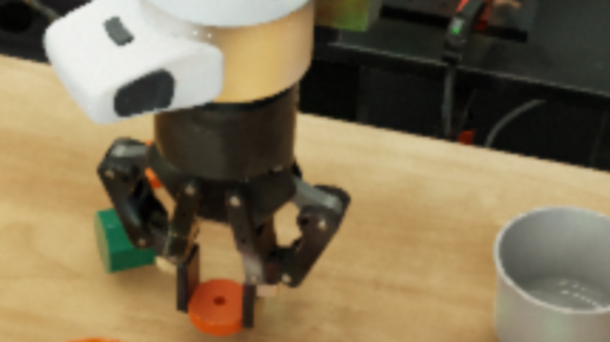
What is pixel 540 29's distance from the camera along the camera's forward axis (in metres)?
1.270

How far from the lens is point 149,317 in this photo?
1.006 meters

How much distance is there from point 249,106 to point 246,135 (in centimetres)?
1.6

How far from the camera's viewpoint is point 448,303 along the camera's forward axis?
1.024m

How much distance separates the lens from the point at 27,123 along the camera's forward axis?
113.4 centimetres

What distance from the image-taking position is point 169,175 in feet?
3.035

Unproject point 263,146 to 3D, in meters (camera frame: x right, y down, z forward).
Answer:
(-0.021, -0.012, 0.876)

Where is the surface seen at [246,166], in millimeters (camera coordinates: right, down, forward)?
(-30, -2, 879)

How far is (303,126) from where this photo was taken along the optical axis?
114.3cm

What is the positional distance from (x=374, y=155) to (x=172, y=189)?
0.226 m

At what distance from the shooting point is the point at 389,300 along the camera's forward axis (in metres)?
1.024

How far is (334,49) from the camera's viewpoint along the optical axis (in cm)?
125.2
